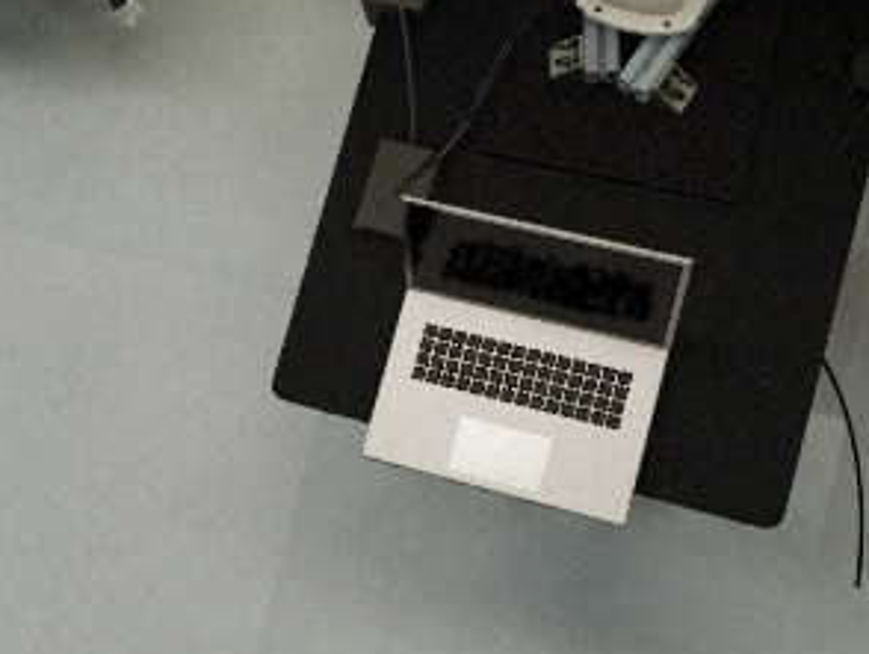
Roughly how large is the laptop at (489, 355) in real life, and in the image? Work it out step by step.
Physical size ~ 30.9 cm
Edges: (394, 334), (658, 393)
Size in pixels = sqrt((658 - 394)**2 + (393 - 334)**2) = 271 px
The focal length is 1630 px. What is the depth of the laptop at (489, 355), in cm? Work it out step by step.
Depth = focal length * physical size / size in pixels = 1630 * 30.9 / 271 = 185.9 cm
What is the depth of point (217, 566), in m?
2.687
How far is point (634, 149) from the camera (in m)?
1.914
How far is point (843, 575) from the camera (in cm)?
246.8
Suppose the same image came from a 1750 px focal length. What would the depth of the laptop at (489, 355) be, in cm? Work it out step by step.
Depth = focal length * physical size / size in pixels = 1750 * 30.9 / 271 = 199.5 cm
